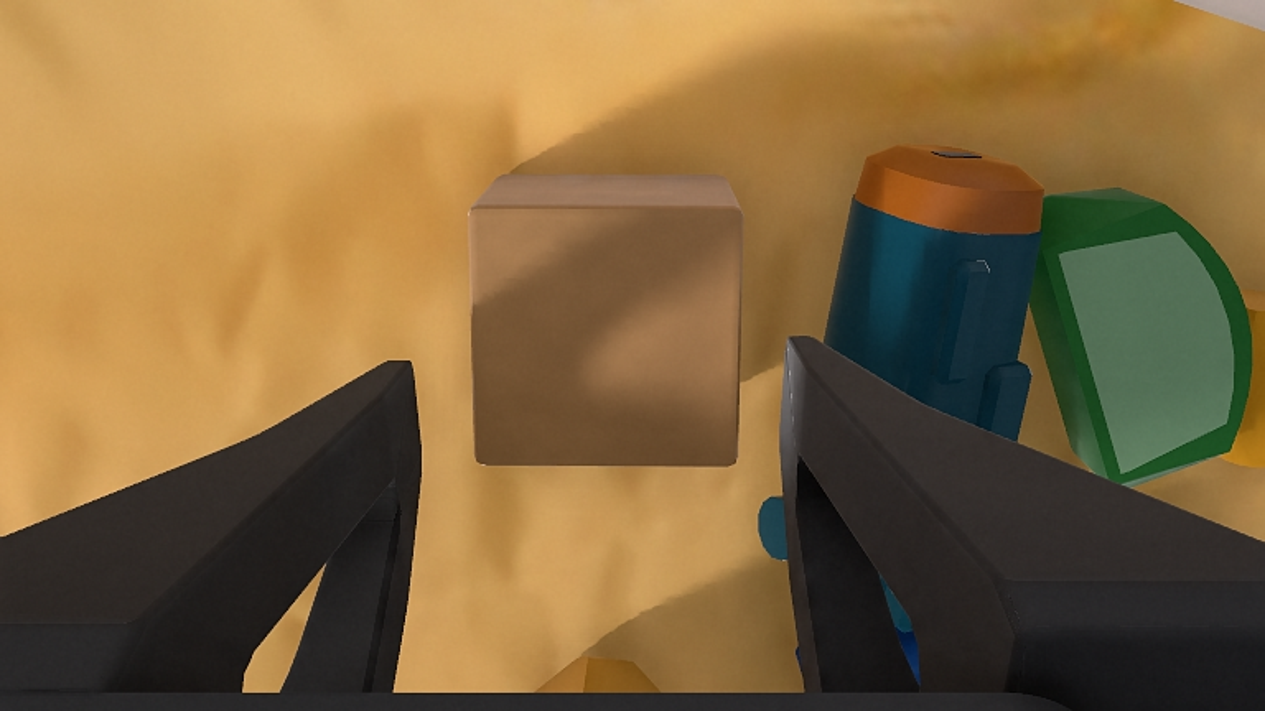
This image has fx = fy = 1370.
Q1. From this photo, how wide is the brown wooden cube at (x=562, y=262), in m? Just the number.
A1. 0.030

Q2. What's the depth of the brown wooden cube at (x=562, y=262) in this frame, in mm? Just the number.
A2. 150

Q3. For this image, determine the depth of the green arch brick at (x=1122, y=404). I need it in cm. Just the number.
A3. 16.9

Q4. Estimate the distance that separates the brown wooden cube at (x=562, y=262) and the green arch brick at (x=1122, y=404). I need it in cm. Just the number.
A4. 7.2

